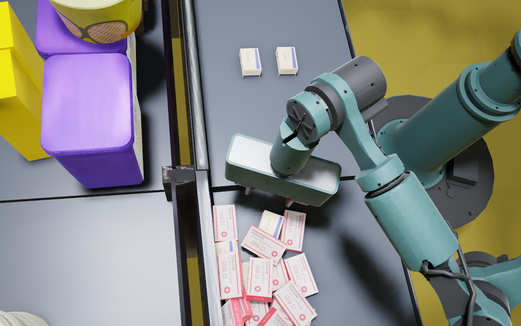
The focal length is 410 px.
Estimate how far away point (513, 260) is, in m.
0.474
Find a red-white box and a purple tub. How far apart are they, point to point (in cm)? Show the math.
Red-white box: at (294, 309), depth: about 66.0 cm
Purple tub: at (88, 109), depth: about 56.2 cm
Gap across the image: about 42.1 cm
Depth gap = 66.0 - 56.2 = 9.8 cm
Distance = sqrt(gap across the image^2 + depth gap^2) = sqrt(42.1^2 + 9.8^2) = 43.2 cm
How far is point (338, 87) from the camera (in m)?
0.411
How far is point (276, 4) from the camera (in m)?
0.910
